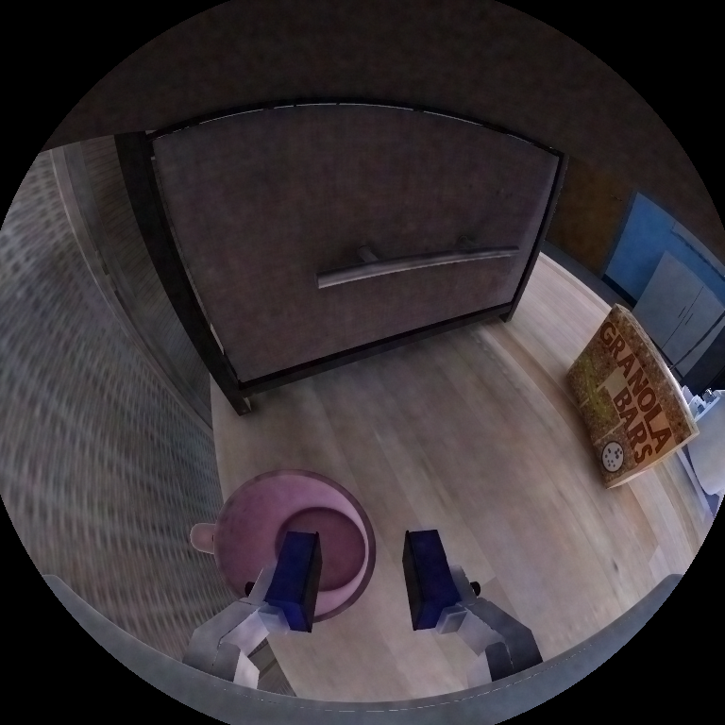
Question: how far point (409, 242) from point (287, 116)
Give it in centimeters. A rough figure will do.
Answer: 13

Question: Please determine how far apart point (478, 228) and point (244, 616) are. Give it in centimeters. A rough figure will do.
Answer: 28

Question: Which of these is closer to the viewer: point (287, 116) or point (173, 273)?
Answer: point (287, 116)

